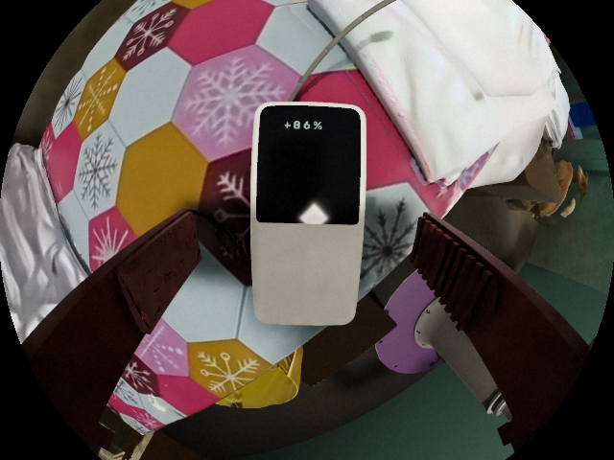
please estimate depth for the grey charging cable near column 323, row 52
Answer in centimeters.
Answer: 9.1 cm
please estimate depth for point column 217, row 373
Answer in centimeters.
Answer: 17.1 cm
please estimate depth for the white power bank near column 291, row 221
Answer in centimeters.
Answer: 11.9 cm
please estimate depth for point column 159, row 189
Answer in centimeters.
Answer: 14.5 cm
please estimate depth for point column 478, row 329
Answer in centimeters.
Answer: 4.0 cm
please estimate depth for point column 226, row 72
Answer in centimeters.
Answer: 13.1 cm
